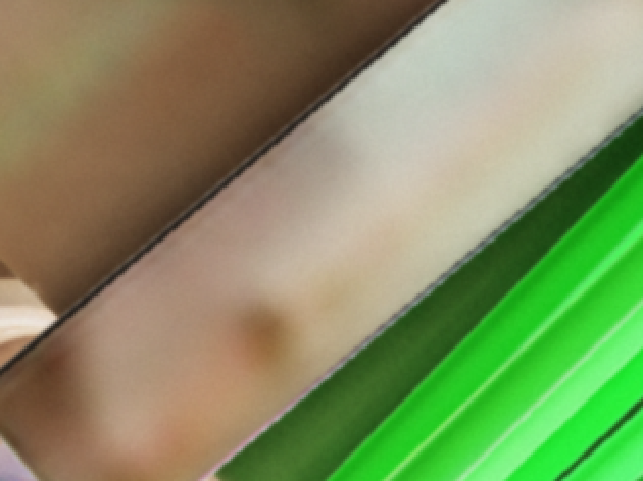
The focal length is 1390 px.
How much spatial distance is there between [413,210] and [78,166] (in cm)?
4.8

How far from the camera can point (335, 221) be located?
170 millimetres

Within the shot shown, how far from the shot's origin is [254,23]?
0.628 ft

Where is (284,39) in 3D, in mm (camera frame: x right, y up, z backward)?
(-5, 27, -192)

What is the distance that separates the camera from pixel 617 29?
174 mm

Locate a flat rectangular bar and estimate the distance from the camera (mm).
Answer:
(499,70), 172 mm

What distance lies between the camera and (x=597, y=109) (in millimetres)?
173

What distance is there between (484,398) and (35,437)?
0.055 m

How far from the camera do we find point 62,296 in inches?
7.41

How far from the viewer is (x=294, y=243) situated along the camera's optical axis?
0.169 meters

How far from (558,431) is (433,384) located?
0.062ft

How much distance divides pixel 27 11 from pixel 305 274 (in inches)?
2.16

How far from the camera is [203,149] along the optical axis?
190 millimetres

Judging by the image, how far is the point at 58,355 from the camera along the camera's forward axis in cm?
16.6

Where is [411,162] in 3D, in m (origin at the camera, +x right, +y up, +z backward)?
(0.011, 0.009, -0.171)
